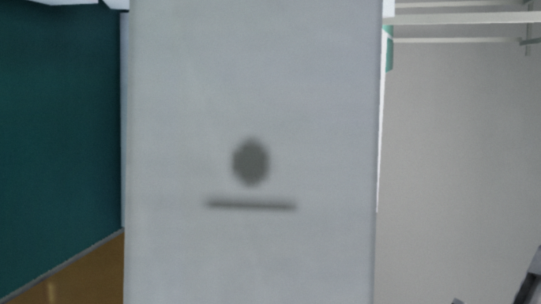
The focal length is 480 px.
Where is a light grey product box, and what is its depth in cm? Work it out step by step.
Pixel: (283, 24)
Endpoints: (127, 119), (378, 124)
Size in the image = sqrt((378 - 127)**2 + (124 - 119)**2) = 251 px
True size ~ 3.4 cm
Depth = focal length * true size / size in the image = 480 * 3.4 / 251 = 6.5 cm
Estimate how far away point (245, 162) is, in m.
0.064
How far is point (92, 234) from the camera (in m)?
0.334
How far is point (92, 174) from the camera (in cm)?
33.1
